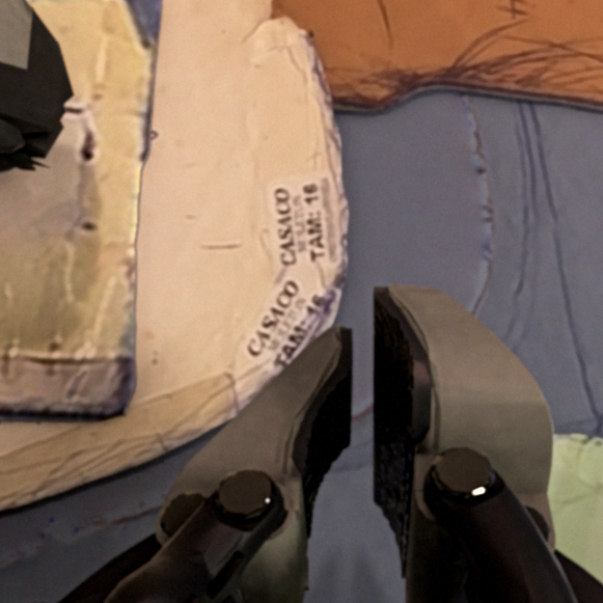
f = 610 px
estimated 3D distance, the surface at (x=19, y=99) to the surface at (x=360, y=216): 10.7 cm
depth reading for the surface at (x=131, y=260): 21.6 cm
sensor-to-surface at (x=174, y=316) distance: 21.2 cm
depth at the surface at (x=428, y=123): 22.2 cm
